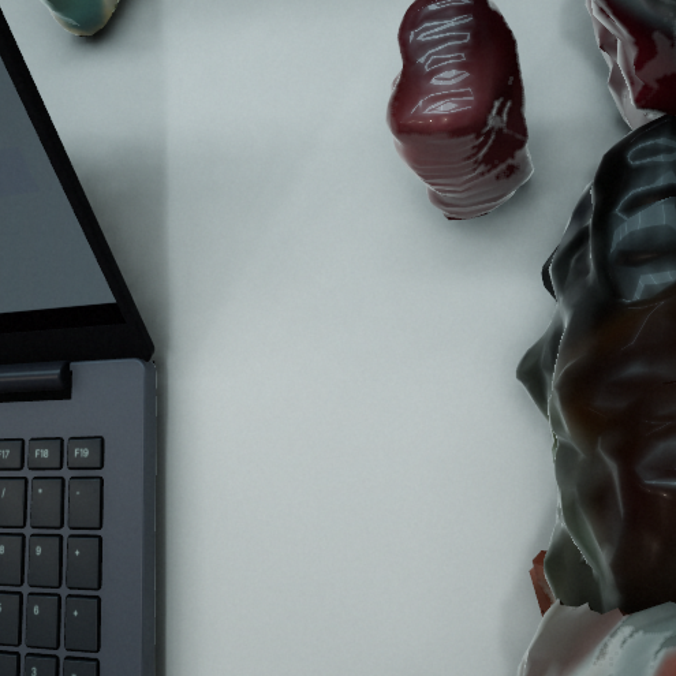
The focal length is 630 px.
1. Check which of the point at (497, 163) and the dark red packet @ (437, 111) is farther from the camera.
the point at (497, 163)
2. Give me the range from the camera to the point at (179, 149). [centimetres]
roughly 23.3 cm
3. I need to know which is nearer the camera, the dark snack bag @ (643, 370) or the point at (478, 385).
the dark snack bag @ (643, 370)
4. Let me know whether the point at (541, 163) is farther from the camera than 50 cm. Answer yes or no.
no
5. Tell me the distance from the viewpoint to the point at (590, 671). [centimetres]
roughly 11.5 cm
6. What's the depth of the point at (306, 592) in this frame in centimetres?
roughly 20.9 cm
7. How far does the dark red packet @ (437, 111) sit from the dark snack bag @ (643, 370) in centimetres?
roughly 7.4 cm
